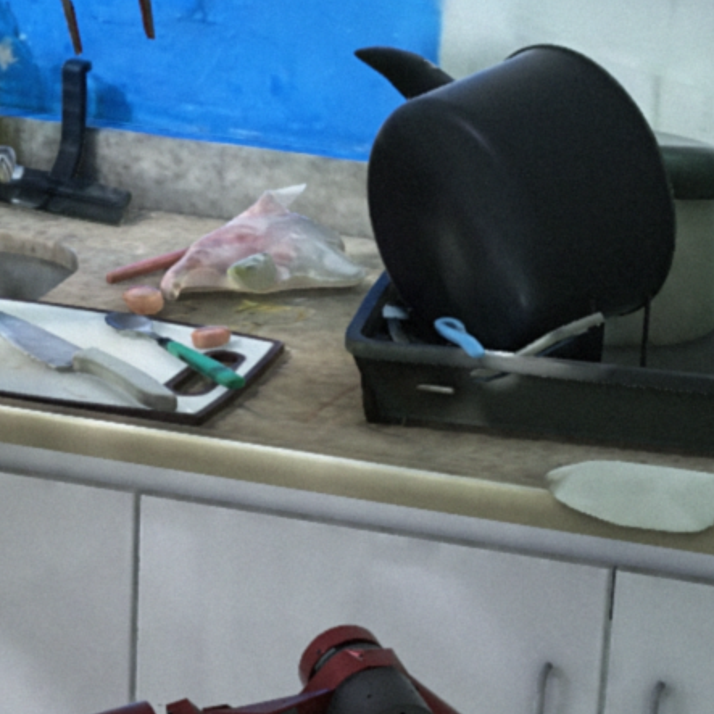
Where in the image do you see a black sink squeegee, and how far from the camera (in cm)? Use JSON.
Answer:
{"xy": [45, 197], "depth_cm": 313.8}

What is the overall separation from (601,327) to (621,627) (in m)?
0.236

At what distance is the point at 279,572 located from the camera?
259.5 centimetres

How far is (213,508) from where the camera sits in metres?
2.596

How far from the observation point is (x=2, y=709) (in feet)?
8.902

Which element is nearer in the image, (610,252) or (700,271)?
(610,252)

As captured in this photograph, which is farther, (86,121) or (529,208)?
(86,121)

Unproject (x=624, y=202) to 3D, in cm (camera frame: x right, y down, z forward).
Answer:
(21.1, -12.2, 257.5)

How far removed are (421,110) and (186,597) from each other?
1.427 ft

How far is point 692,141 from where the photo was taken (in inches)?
112.58

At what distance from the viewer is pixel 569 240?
8.360ft

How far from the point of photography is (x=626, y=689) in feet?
8.314

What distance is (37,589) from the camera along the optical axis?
2.668 m

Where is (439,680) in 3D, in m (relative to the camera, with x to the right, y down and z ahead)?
(0.065, 0.257, 2.581)

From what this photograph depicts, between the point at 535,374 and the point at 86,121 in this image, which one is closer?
the point at 535,374

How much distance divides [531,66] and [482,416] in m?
0.285

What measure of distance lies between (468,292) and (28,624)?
0.457 meters

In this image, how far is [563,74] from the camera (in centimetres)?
260.9
